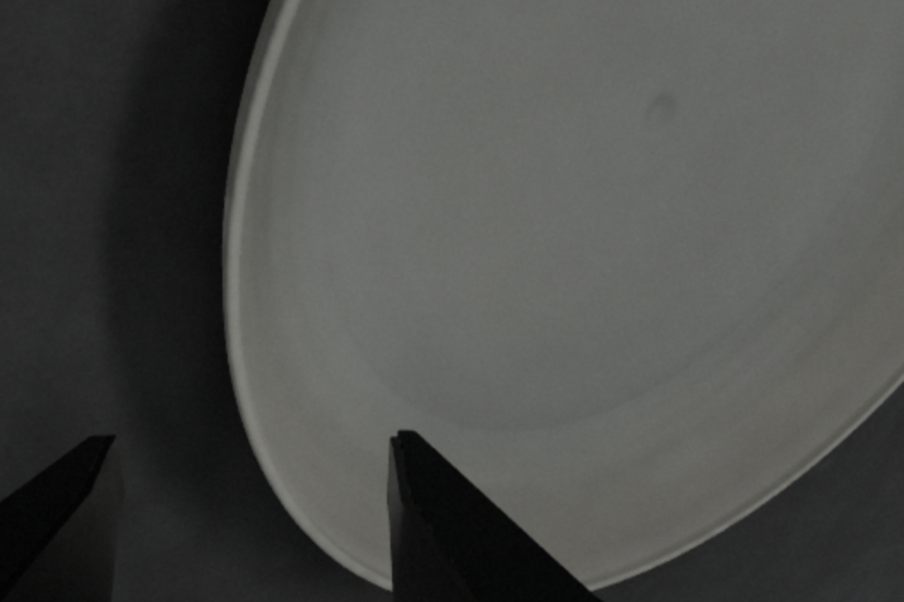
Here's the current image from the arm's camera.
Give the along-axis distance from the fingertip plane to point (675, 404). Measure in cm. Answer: Roughly 10.8 centimeters ahead of the tips.
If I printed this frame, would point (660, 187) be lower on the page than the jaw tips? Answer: No.
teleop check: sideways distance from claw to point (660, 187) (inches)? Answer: Roughly 2.9 inches right for point (660, 187).
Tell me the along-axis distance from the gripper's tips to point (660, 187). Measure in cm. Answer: 10.2 centimeters in the pointing direction.
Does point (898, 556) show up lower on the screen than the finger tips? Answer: Yes.
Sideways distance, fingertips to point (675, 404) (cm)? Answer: I'd say 9.1 centimeters right.
